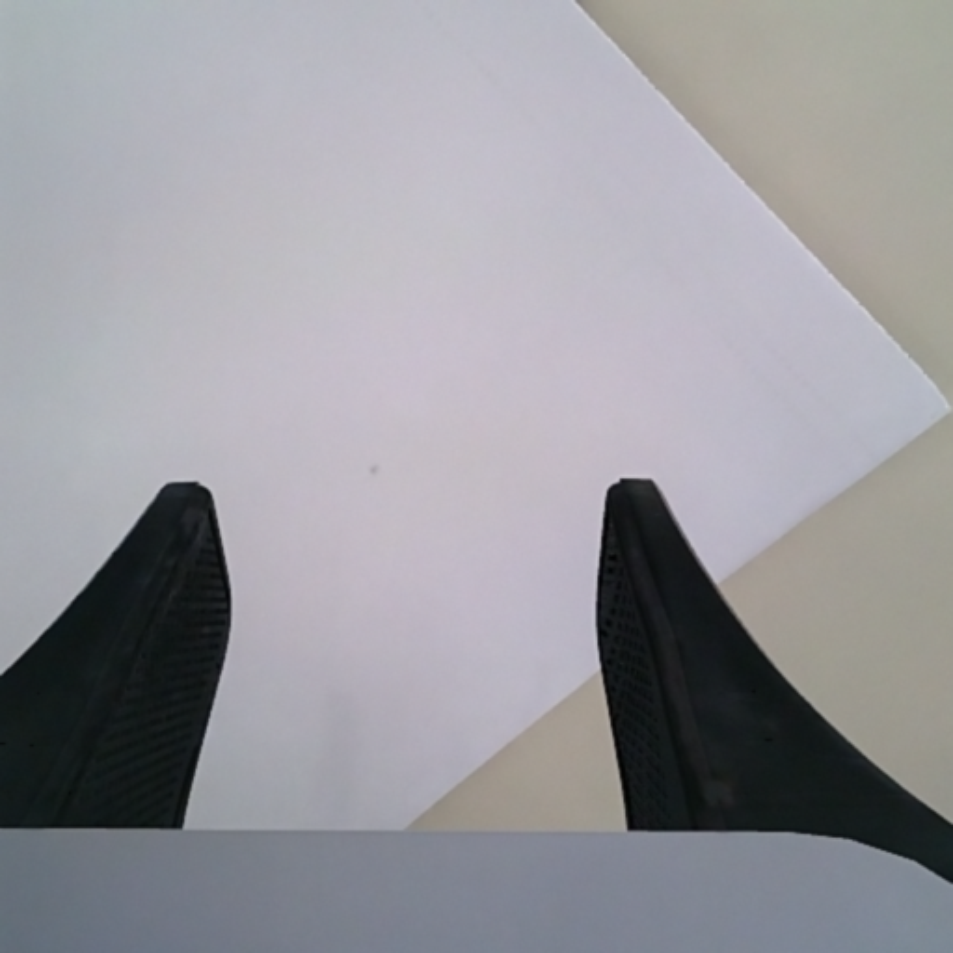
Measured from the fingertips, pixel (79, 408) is 7 inches away.
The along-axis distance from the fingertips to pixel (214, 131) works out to 6 inches.
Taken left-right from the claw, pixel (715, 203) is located 2 inches to the right.
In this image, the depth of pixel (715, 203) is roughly 9 inches.
